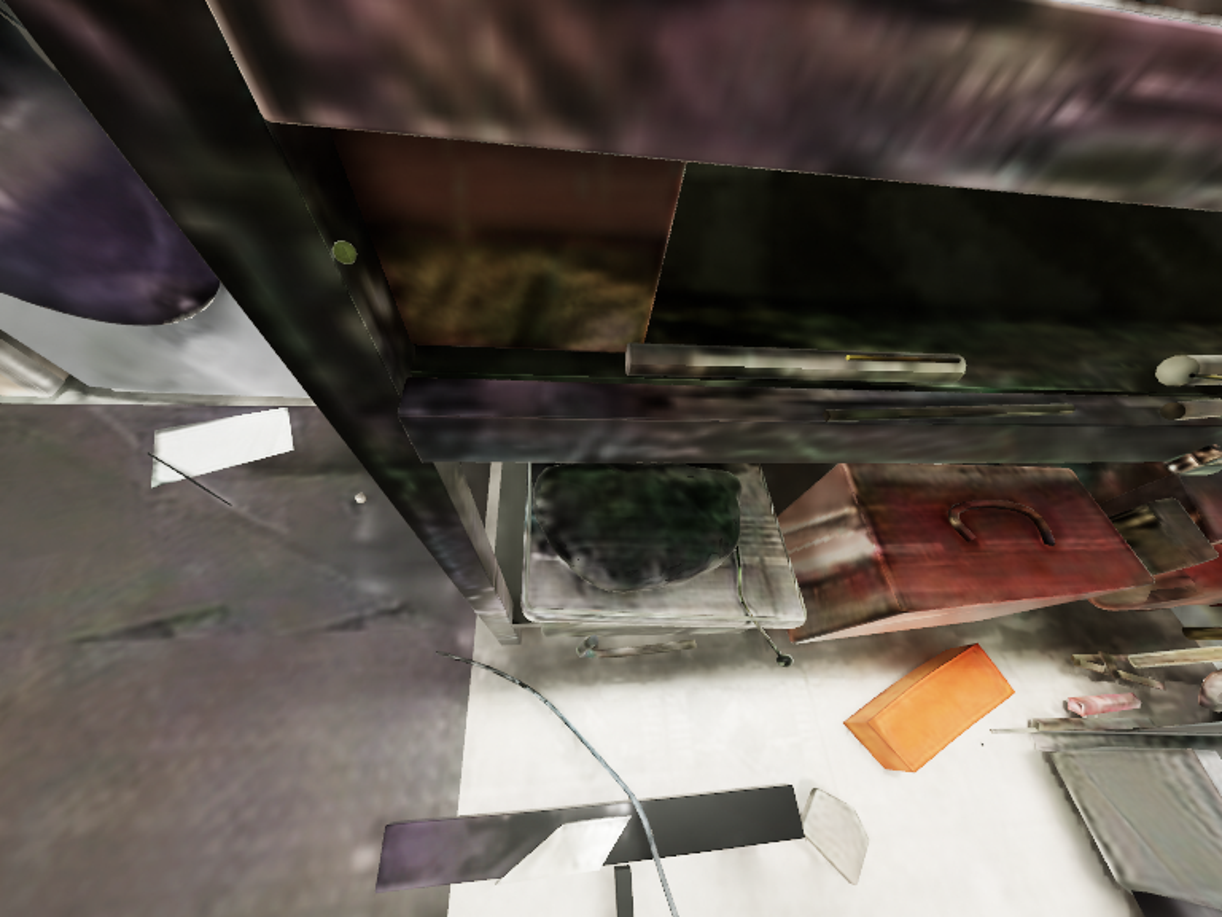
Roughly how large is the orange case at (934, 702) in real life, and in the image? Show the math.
True size ≈ 30.9 cm
Opposite edges: (870, 754), (989, 659)
Size in pixels = √((989 - 870)² + (754 - 659)²) = 152 px
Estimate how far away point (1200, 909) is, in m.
0.60
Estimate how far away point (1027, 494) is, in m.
0.59
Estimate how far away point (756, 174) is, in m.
0.36
